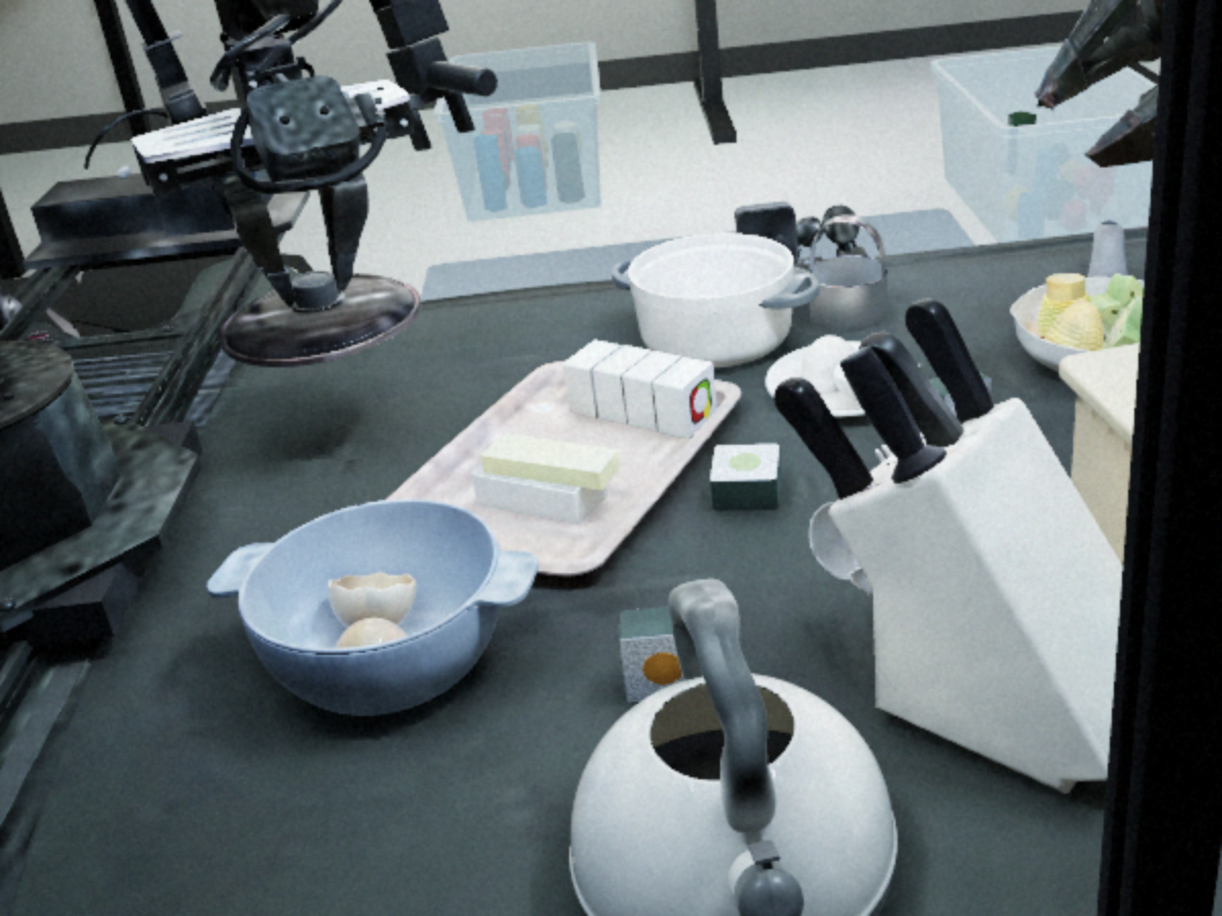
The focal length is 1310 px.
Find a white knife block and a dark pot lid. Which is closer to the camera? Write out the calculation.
White knife block: pixel (1016, 637), depth ≈ 50.7 cm
Dark pot lid: pixel (327, 315), depth ≈ 78.6 cm
Depths: 50.7 < 78.6
Closer to the camera: white knife block
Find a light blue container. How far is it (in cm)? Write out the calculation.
Position in the image: (266, 578)
Edges: (279, 683), (456, 506)
Span in pixels = √((456 − 279)² + (683 − 506)²) = 250 px
Actual span ≈ 12.2 cm
Distance from the camera = focal length × actual span / span in pixels = 1310 × 12.2 / 250 = 63.9 cm
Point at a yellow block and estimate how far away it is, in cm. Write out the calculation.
Position in the image: (504, 458)
Edges: (483, 451), (618, 471)
Span in pixels = √((618 − 483)² + (471 − 451)²) = 136 px
Actual span ≈ 7.8 cm
Distance from the camera = focal length × actual span / span in pixels = 1310 × 7.8 / 136 = 75.1 cm
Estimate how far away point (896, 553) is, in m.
0.530
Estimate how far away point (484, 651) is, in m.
0.642
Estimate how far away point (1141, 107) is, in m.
0.629
